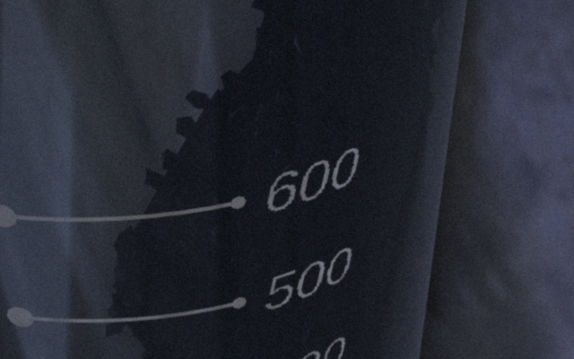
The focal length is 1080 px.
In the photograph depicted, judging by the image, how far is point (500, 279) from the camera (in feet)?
0.540

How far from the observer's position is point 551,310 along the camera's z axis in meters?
0.157

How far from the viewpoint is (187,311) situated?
117mm

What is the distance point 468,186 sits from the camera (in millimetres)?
164

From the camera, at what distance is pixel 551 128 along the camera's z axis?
0.146m

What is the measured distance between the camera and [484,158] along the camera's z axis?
6.28 inches

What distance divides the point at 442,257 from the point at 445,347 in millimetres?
17

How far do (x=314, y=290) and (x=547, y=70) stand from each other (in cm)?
4.6

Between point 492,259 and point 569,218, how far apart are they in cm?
1.9

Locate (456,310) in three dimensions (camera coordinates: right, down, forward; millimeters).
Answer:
(27, 21, 176)

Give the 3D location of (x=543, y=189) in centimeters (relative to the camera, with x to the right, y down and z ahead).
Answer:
(3.6, 0.1, 15.1)

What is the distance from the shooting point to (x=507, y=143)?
155mm

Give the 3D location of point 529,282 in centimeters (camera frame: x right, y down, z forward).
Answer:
(3.5, 1.5, 15.9)

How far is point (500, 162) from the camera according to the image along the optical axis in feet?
0.515

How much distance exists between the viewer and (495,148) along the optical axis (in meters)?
0.157
